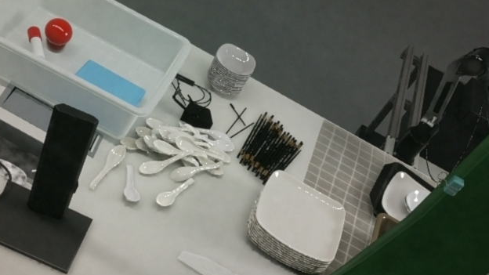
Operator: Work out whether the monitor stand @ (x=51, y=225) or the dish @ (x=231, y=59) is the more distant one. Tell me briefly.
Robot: The dish is more distant.
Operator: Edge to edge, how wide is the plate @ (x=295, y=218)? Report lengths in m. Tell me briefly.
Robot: Just about 0.24 m.
